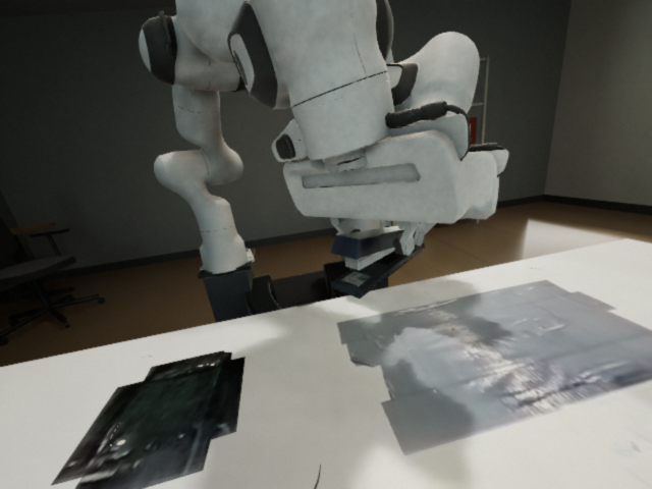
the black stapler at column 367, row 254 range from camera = 26.7 cm
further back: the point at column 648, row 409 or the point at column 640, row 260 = the point at column 640, row 260
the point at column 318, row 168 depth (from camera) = 26.1 cm
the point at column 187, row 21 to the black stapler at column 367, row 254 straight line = 44.0 cm
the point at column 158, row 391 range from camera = 29.0 cm
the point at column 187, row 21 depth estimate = 38.0 cm
